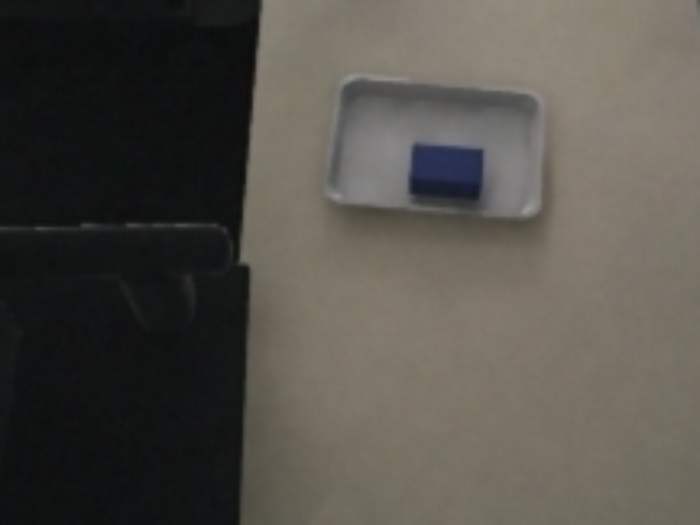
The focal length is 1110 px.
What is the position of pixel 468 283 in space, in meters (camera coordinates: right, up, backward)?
(0.177, -0.032, -1.624)

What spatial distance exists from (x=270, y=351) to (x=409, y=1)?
677mm

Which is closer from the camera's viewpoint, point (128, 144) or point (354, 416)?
point (354, 416)

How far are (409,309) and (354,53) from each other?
476 millimetres

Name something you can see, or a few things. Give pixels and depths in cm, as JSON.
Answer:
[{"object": "white tray", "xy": [377, 153], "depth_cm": 173.3}, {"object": "blue box", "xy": [445, 179], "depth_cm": 165.3}]

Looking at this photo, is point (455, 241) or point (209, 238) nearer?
point (209, 238)

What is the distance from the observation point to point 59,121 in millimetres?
2683

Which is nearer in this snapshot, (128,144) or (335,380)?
(335,380)

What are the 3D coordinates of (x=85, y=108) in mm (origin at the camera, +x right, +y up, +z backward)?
(-620, 365, -2699)

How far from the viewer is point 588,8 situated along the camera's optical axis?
6.116ft

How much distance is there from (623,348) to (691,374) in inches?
4.05

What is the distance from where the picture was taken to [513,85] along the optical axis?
1.79 m

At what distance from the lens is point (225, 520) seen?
1.46 metres

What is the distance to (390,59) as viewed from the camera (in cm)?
182.3

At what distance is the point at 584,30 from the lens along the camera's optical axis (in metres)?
1.84

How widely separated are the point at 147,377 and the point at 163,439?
9.4cm

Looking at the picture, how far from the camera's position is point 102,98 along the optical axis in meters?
2.71

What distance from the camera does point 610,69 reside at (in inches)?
70.92
